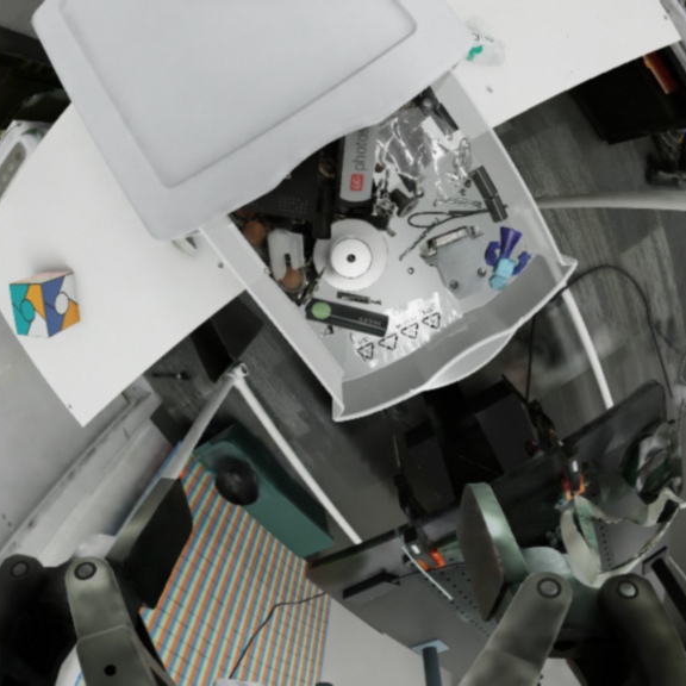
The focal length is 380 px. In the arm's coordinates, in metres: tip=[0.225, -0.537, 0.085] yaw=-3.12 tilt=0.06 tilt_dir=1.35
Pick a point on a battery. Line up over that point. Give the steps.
Battery: at (328, 317)
Spot straight below the gripper: (339, 341)
Error right in the image ~ -0.007 m
Error up in the image ~ 0.020 m
Image right, in the arm's axes = (cos(yaw), sin(yaw)) = (cos(-3.12), sin(-3.12)) = (-1.000, -0.022)
Image up, in the arm's axes = (-sin(yaw), cos(yaw)) = (0.022, -1.000)
Move = error right * image right + error up * image up = -0.007 * (-1.000, -0.022) + 0.020 * (0.022, -1.000) = (0.007, -0.020) m
Goal = tip + move = (0.225, -0.537) + (0.007, -0.020) = (0.232, -0.557) m
Length of the move = sqrt(0.007**2 + (-0.020)**2) = 0.021 m
Already lined up (within 0.02 m)? 0.021 >= 0.02, so no
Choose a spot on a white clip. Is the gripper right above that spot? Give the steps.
White clip: at (278, 251)
Spot straight below the gripper: (339, 341)
Error right in the image ~ -0.033 m
Error up in the image ~ 0.061 m
Image right, in the arm's axes = (cos(yaw), sin(yaw)) = (cos(-3.12), sin(-3.12)) = (-1.000, -0.022)
Image up, in the arm's axes = (-sin(yaw), cos(yaw)) = (0.022, -1.000)
Move = error right * image right + error up * image up = -0.033 * (-1.000, -0.022) + 0.061 * (0.022, -1.000) = (0.034, -0.060) m
Goal = tip + move = (0.225, -0.537) + (0.034, -0.060) = (0.259, -0.597) m
Length of the move = sqrt(0.034**2 + (-0.060)**2) = 0.069 m
Lined up (within 0.02 m)? 0.069 >= 0.02, so no
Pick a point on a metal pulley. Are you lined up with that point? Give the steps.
Metal pulley: at (343, 254)
Spot straight below the gripper: (339, 341)
Error right in the image ~ 0.003 m
Error up in the image ~ 0.058 m
Image right, in the arm's axes = (cos(yaw), sin(yaw)) = (cos(-3.12), sin(-3.12)) = (-1.000, -0.022)
Image up, in the arm's axes = (-sin(yaw), cos(yaw)) = (0.022, -1.000)
Move = error right * image right + error up * image up = 0.003 * (-1.000, -0.022) + 0.058 * (0.022, -1.000) = (-0.002, -0.058) m
Goal = tip + move = (0.225, -0.537) + (-0.002, -0.058) = (0.223, -0.595) m
Length of the move = sqrt((-0.002)**2 + (-0.058)**2) = 0.058 m
Lined up (within 0.02 m)? 0.058 >= 0.02, so no
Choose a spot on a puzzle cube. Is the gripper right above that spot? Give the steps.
Puzzle cube: at (43, 301)
Spot straight below the gripper: (339, 341)
Error right in the image ~ -0.302 m
Error up in the image ~ 0.023 m
Image right, in the arm's axes = (cos(yaw), sin(yaw)) = (cos(-3.12), sin(-3.12)) = (-1.000, -0.022)
Image up, in the arm's axes = (-sin(yaw), cos(yaw)) = (0.022, -1.000)
Move = error right * image right + error up * image up = -0.302 * (-1.000, -0.022) + 0.023 * (0.022, -1.000) = (0.303, -0.016) m
Goal = tip + move = (0.225, -0.537) + (0.303, -0.016) = (0.528, -0.553) m
Length of the move = sqrt(0.303**2 + (-0.016)**2) = 0.303 m
Lined up (within 0.02 m)? 0.303 >= 0.02, so no
